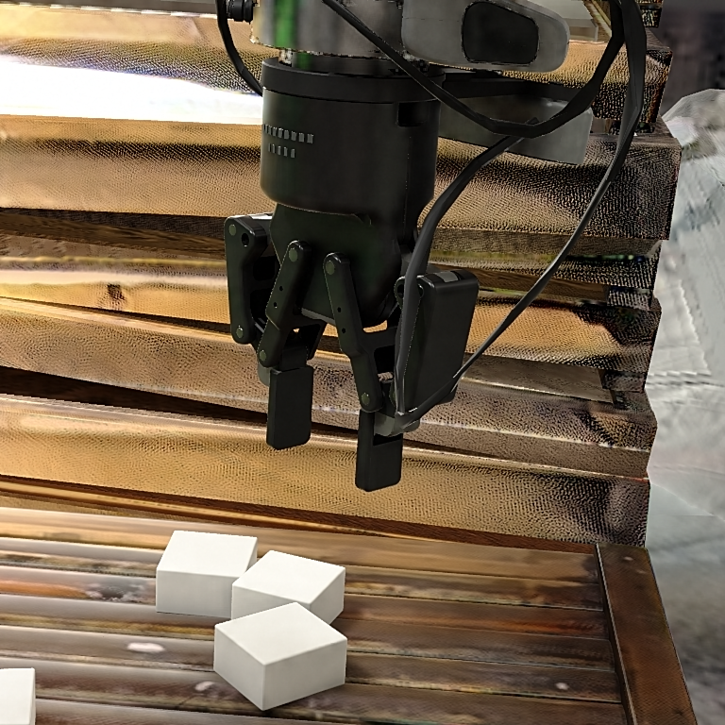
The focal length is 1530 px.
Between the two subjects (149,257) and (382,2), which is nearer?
(382,2)

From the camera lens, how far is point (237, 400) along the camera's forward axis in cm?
93.2

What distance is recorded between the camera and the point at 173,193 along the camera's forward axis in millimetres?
872

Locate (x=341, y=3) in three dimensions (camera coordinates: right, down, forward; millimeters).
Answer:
(-8, -139, 592)

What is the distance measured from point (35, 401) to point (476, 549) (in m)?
0.286

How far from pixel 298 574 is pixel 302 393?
0.135 m

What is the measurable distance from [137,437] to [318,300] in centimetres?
30.1

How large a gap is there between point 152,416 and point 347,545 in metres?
0.147

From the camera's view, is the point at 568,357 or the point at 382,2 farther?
the point at 568,357

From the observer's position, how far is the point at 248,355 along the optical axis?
918mm

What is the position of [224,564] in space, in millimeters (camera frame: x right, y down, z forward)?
(-73, 107, 808)

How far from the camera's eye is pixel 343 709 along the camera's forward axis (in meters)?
0.729

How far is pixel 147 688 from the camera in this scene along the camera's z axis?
736mm

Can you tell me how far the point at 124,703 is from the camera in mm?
728

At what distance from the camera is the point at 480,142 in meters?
0.677

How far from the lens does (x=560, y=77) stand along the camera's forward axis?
2.818ft

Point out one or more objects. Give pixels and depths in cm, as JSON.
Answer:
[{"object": "white block", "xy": [183, 575], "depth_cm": 80.0}]
